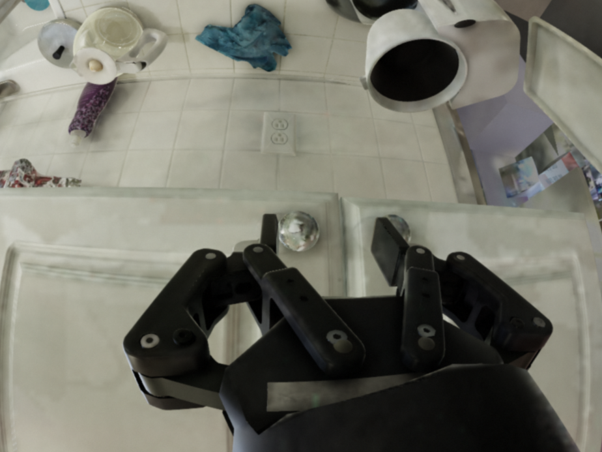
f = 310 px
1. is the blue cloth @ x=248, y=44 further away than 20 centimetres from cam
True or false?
True.
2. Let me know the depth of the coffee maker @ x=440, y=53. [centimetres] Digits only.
35.6
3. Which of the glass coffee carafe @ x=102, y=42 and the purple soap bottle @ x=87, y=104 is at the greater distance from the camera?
purple soap bottle
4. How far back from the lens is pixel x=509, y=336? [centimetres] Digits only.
8.1
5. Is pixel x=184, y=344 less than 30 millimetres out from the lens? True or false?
False.
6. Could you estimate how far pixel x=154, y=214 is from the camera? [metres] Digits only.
0.234
